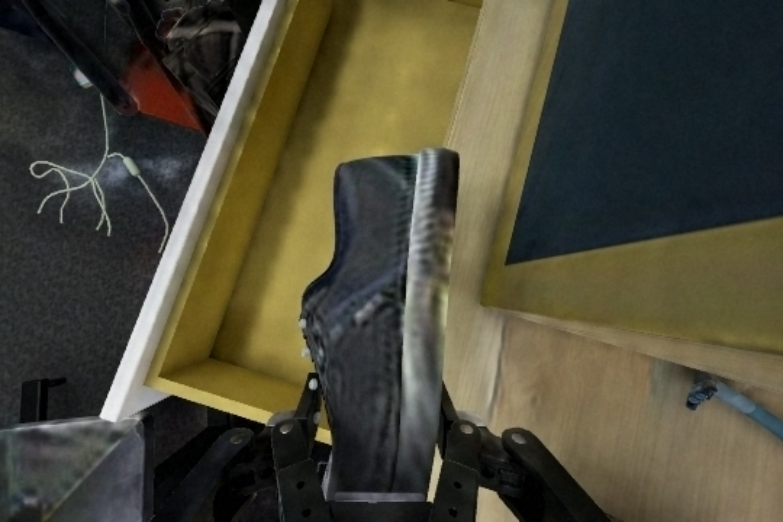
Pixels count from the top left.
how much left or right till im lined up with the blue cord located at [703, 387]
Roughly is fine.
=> Right: 10 inches.
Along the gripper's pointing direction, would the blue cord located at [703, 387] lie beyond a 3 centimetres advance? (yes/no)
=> Yes.
